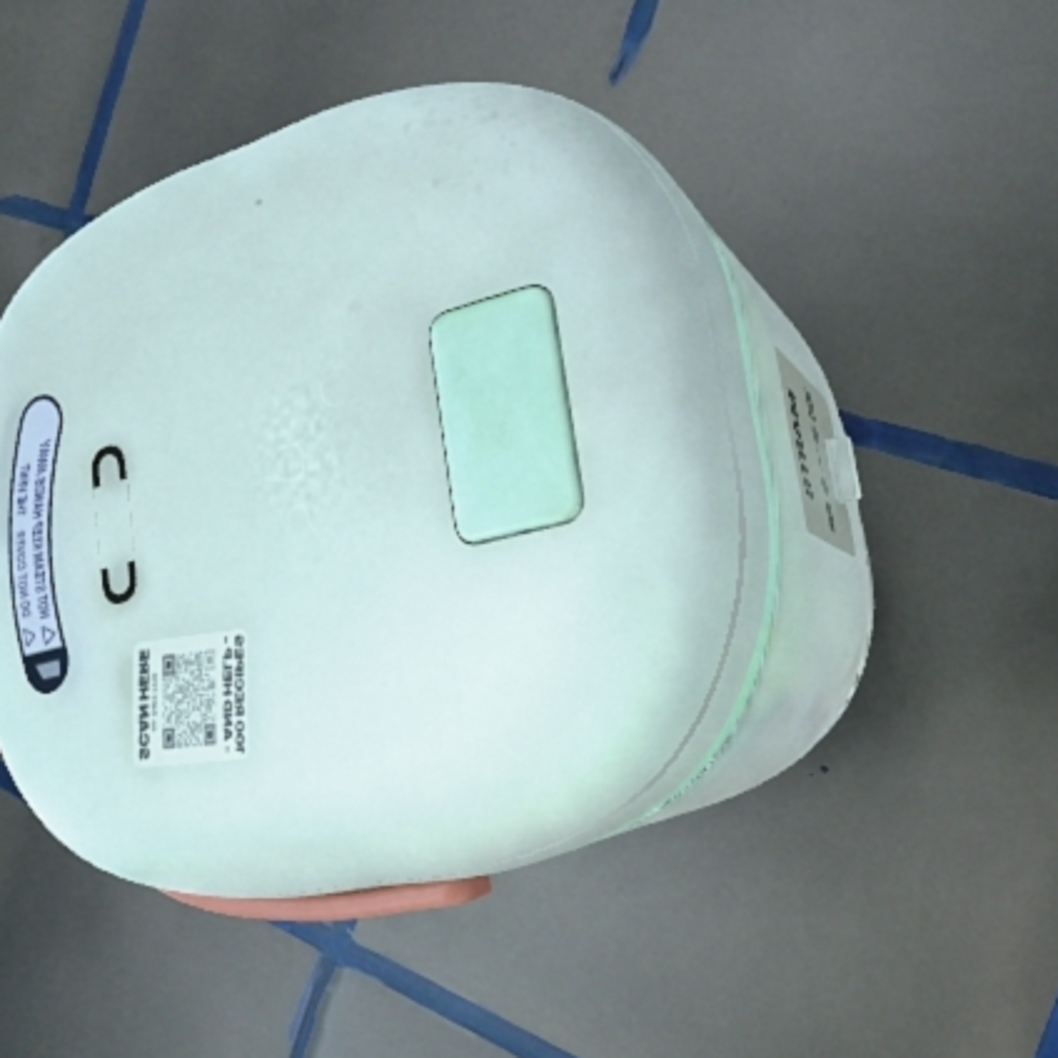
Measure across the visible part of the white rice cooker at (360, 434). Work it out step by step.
Physical size ~ 15.7 cm
Edges: (244, 145), (533, 863)
Apparent size = sqrt((533 - 244)**2 + (863 - 145)**2) = 774 px
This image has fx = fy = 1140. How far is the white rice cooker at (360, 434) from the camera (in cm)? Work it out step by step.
Distance from the camera = focal length * physical size / apparent size = 1140 * 15.7 / 774 = 23.1 cm
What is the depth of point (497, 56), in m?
0.44
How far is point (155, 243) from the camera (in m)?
0.24
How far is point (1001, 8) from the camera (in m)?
0.37
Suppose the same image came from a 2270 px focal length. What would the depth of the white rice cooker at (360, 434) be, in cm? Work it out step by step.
Distance from the camera = focal length * physical size / apparent size = 2270 * 15.7 / 774 = 46.0 cm
